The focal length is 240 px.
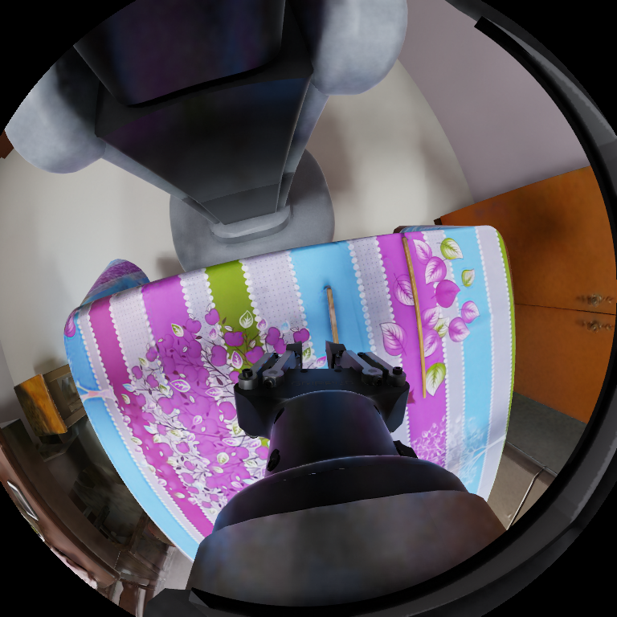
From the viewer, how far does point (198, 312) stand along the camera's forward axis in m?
0.275

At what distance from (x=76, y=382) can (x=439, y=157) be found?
1654 millimetres

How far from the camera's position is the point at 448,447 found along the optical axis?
34.1cm

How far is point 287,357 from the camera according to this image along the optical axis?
143 millimetres

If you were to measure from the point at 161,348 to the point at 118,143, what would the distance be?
0.791 ft

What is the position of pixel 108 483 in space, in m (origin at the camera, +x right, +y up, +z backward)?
(-1.330, -1.160, -0.916)

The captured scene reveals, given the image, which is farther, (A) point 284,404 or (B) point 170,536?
(B) point 170,536

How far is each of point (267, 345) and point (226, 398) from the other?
90 millimetres

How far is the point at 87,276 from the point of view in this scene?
0.835 meters

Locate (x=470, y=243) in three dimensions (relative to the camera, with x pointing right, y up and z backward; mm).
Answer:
(258, 103, -319)

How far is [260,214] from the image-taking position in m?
0.601

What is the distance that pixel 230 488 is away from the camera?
29.4 centimetres

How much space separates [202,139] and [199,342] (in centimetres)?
22.5

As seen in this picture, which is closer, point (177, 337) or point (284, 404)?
point (284, 404)

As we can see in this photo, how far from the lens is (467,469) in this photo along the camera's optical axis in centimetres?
35.9

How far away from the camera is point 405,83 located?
0.967m

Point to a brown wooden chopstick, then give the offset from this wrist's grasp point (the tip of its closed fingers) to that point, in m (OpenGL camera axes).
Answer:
[414,294], offset (0.136, 0.051, -0.068)
